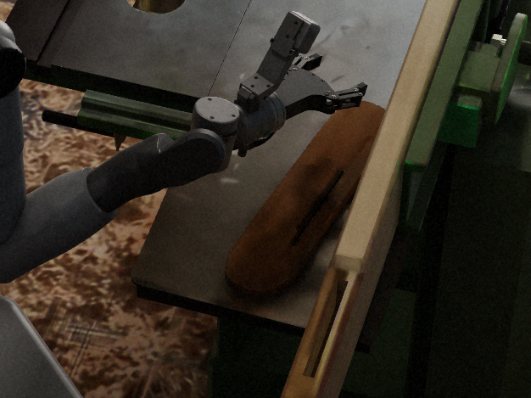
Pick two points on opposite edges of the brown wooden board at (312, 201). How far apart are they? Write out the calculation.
Physical span ≈ 9.1 cm
Endpoints: (281, 180), (335, 217)
Span in pixels = sqrt((335 - 281)^2 + (217 - 180)^2) = 65 px
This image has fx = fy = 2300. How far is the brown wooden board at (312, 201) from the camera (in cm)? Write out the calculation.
Distance = focal length * physical span / span in pixels = 2300 * 9.1 / 65 = 322.0 cm
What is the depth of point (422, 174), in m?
3.093
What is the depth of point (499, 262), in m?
3.234
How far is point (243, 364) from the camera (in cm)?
365.8
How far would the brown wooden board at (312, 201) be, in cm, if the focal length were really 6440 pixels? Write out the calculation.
Distance = focal length * physical span / span in pixels = 6440 * 9.1 / 65 = 901.6 cm
